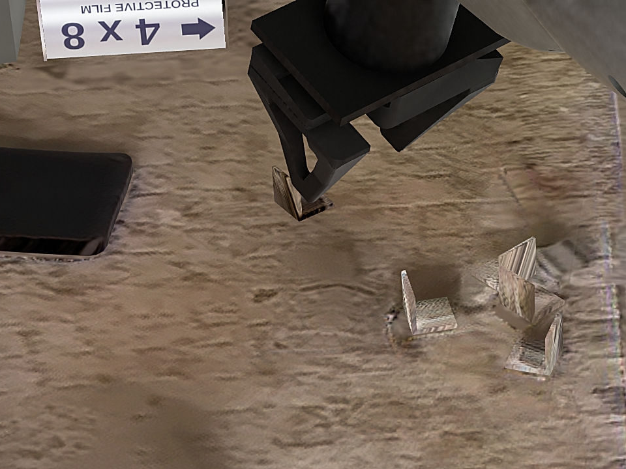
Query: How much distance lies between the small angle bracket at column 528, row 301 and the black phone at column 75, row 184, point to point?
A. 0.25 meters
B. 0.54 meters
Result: A
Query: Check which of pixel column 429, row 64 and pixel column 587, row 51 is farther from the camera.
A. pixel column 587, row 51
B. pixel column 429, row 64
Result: B
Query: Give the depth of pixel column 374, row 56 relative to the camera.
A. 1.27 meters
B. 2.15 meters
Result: A
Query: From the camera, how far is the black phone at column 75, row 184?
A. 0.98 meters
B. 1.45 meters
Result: B
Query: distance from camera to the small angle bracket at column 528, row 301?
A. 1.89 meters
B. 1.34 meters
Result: B
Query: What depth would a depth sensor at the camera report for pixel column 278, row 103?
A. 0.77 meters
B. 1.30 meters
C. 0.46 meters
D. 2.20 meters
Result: B
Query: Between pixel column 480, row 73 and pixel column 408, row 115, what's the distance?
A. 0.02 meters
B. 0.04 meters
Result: B
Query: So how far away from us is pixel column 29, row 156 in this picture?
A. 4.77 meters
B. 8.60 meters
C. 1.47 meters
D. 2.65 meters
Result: C
